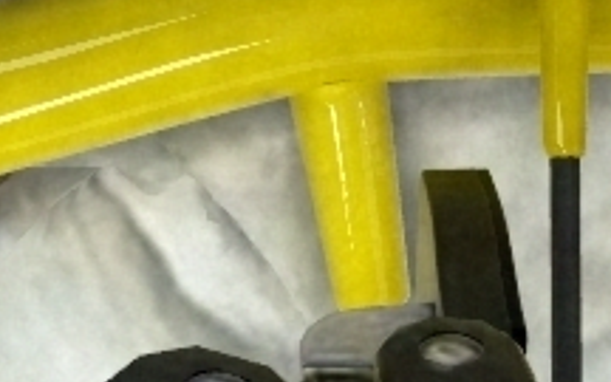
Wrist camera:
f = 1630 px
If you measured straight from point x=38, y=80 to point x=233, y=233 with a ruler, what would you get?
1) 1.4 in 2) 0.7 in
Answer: 1
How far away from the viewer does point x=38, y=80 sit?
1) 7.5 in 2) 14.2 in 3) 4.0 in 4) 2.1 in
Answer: 1
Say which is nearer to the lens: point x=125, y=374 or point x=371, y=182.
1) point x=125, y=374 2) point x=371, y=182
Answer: 1
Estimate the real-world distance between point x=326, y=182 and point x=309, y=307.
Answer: 0.9 in
